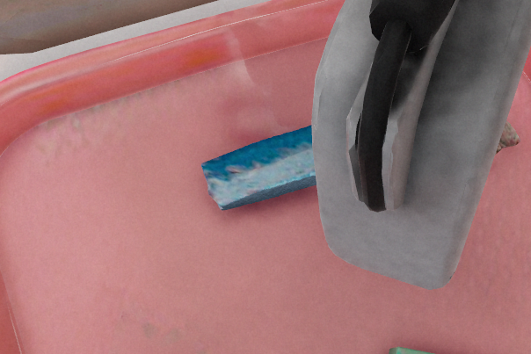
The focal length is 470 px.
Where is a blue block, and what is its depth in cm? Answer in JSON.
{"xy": [290, 153], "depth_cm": 20.1}
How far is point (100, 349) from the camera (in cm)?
18.1
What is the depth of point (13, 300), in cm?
18.3
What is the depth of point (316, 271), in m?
0.204
